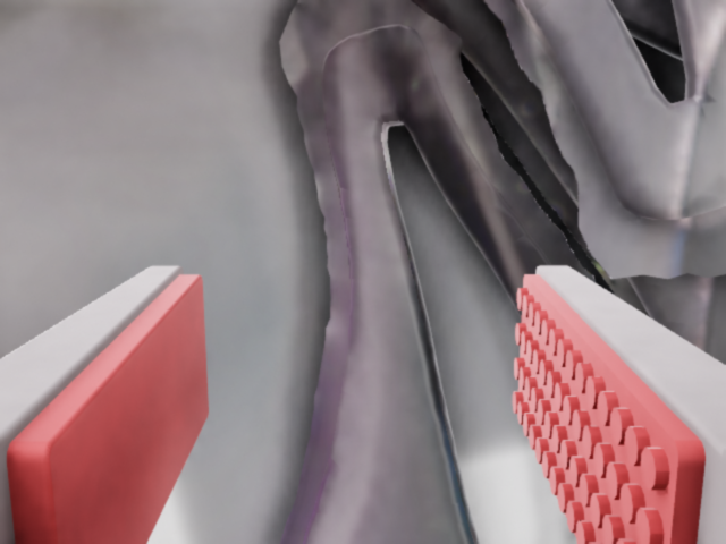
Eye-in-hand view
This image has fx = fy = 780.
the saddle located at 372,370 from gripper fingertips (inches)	3.4
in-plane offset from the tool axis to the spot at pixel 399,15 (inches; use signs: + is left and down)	[-0.4, -2.1]
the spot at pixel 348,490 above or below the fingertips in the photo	below
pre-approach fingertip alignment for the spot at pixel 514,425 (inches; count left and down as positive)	[-1.6, 2.0]
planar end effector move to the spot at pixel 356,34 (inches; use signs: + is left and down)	[0.0, -2.0]
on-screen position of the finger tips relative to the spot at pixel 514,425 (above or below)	above
